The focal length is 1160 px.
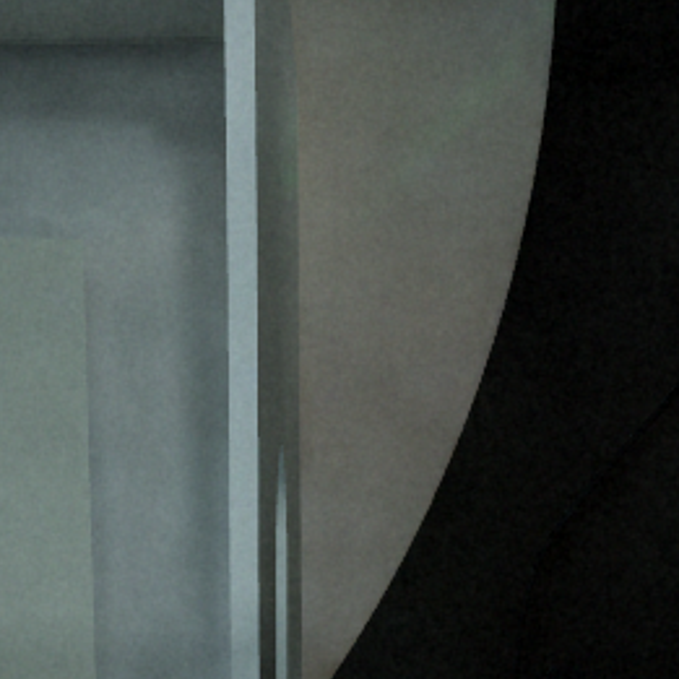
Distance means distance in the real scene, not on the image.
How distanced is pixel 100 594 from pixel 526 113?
0.28 meters

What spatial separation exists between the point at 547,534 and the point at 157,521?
101.4 centimetres

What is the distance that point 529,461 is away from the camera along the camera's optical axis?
1.22 meters

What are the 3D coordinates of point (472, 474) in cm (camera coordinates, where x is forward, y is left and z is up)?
(121.3, -13.8, -14.3)

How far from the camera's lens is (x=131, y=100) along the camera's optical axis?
10.43 inches

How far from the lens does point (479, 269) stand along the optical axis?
0.46m

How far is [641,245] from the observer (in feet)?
4.04

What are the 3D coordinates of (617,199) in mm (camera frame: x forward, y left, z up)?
(1229, -282, 138)

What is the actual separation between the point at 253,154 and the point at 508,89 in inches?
14.78

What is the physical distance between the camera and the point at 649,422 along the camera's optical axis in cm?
122.6

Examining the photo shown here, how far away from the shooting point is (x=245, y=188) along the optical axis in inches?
4.06

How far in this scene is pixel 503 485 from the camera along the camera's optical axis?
121.7cm

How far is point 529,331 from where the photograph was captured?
1.22 m

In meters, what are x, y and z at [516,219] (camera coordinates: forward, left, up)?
(0.464, -0.068, 0.045)

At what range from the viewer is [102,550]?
0.827ft
